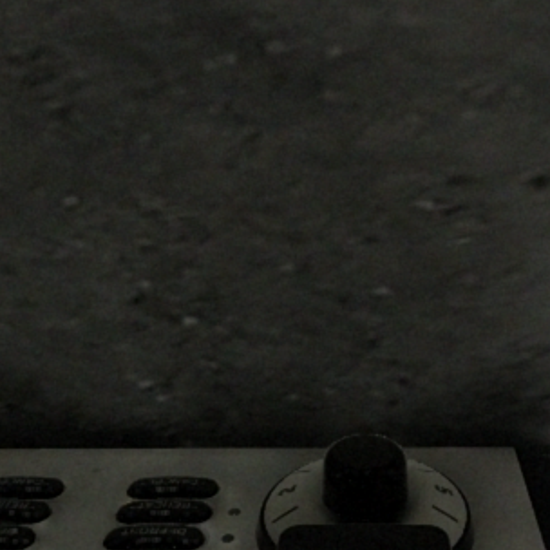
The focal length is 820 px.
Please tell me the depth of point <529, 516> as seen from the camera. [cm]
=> ~19.2 cm.
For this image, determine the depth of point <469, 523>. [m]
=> ~0.185 m.
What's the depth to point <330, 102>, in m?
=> ~0.210 m.
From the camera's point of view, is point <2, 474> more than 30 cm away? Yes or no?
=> No.
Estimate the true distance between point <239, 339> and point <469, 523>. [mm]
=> ~84 mm.
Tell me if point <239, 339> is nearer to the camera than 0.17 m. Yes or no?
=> No.
